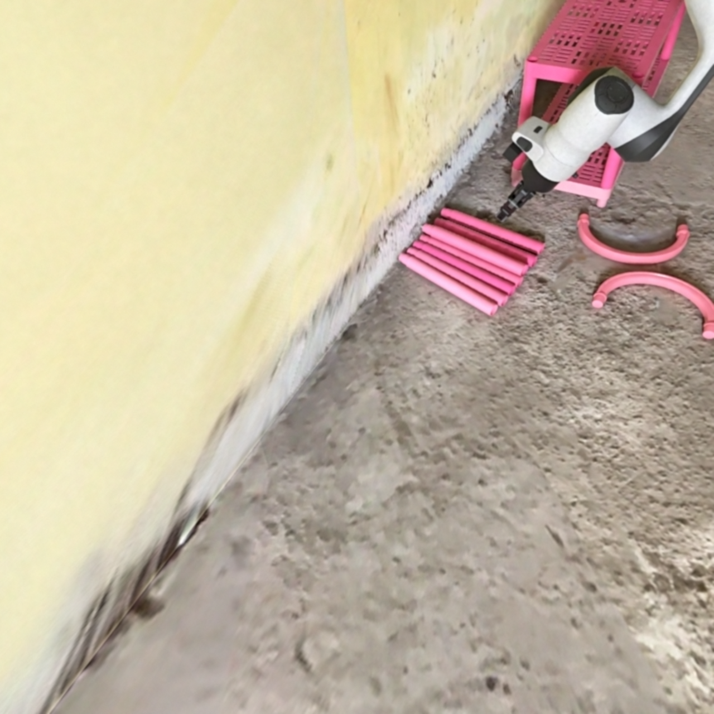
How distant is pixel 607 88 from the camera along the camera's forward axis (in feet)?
3.045

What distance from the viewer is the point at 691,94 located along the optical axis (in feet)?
3.178

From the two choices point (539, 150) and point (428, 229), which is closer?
point (539, 150)

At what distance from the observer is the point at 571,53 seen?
1.164 m

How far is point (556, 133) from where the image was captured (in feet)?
3.315

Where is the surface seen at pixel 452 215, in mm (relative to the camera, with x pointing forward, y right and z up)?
(1332, 218, 322)

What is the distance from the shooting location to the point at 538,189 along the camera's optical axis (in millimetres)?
1108

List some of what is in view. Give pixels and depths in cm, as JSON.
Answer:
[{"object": "pink tube", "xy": [511, 237], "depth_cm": 127.0}, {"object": "pink curved handle", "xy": [682, 231], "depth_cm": 122.3}]

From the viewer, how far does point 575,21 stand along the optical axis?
123.8 centimetres

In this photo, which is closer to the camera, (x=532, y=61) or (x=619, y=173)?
(x=532, y=61)

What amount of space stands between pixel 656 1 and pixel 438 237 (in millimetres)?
683

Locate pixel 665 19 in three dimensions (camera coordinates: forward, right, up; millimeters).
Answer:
(1203, 634, 693)

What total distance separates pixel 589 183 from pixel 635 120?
12.29 inches

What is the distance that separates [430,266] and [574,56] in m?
0.494

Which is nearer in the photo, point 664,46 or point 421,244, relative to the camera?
point 421,244

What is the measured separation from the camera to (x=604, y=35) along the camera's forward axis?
119.0cm

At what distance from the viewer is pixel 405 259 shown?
1264 mm

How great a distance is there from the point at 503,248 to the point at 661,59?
821 millimetres
